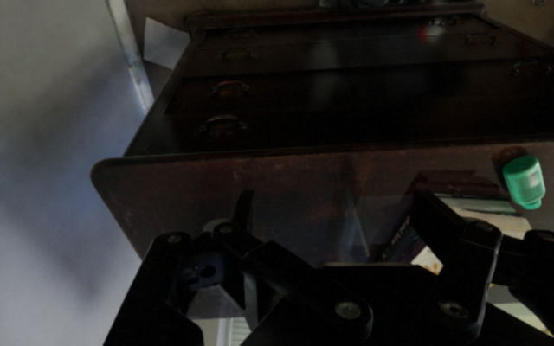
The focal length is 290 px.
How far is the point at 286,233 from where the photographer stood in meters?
0.486

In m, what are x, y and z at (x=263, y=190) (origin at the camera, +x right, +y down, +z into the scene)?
(-0.019, 0.025, 0.417)

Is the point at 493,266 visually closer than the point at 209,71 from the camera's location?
Yes

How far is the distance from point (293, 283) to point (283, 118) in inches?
15.97

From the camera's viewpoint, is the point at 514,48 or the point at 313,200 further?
the point at 514,48

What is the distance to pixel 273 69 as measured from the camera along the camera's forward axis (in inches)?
24.31

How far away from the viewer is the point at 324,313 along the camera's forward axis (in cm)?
7.1

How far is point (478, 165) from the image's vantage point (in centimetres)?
39.9

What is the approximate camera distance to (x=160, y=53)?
1.048m

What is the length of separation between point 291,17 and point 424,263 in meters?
0.764

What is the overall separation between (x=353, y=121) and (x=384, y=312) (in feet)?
1.322

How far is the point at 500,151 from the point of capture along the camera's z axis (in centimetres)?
38.4

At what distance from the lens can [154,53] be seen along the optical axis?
104.4cm

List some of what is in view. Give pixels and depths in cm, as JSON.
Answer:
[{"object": "dresser drawer", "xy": [346, 119], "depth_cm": 45.7}, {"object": "book", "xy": [505, 208], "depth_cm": 43.2}, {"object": "green bottle", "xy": [523, 189], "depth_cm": 39.8}]

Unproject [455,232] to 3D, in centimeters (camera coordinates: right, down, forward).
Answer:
(7.4, 2.5, 12.2)

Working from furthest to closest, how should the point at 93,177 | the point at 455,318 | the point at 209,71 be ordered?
the point at 209,71, the point at 93,177, the point at 455,318

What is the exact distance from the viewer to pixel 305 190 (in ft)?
1.377

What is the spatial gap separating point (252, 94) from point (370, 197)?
0.285m
